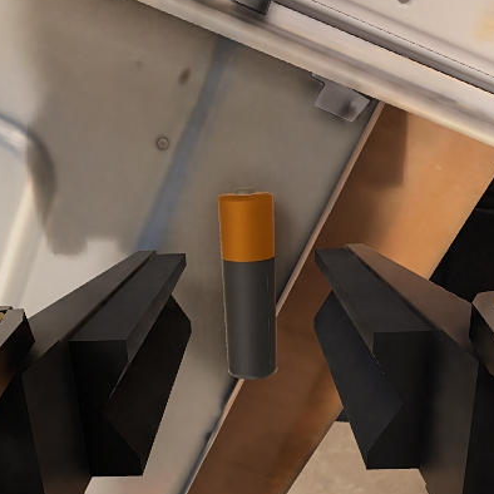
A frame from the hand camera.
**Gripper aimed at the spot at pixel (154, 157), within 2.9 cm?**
no

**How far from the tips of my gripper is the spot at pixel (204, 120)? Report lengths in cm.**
Around 4.5 cm to the spot at pixel (204, 120).

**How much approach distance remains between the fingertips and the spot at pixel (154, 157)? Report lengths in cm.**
The spot at pixel (154, 157) is 1.6 cm ahead.

